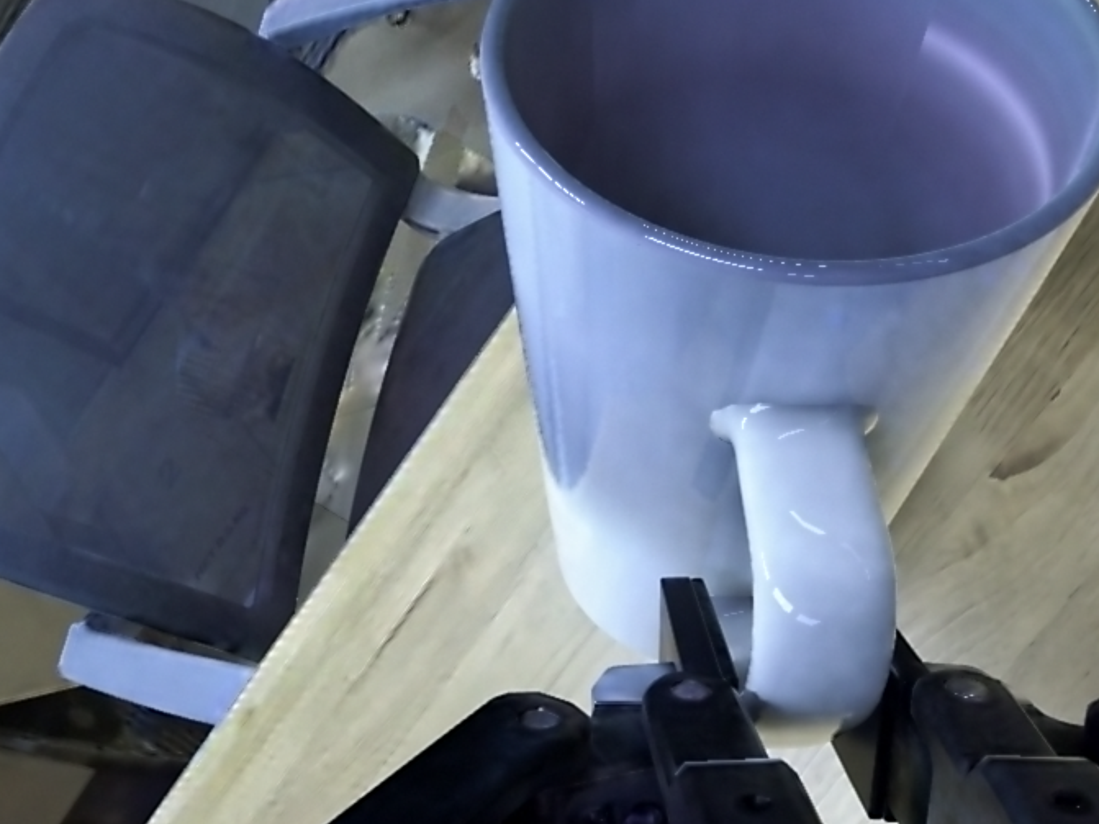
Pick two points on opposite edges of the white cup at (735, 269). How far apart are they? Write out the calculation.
Physical size ≈ 7.1 cm
Edge pixels: (493, 162), (981, 378)
Apparent size = √((981 − 493)² + (378 − 162)²) = 534 px
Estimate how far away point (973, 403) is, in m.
0.404
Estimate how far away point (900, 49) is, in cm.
17.0
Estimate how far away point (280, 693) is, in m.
0.588
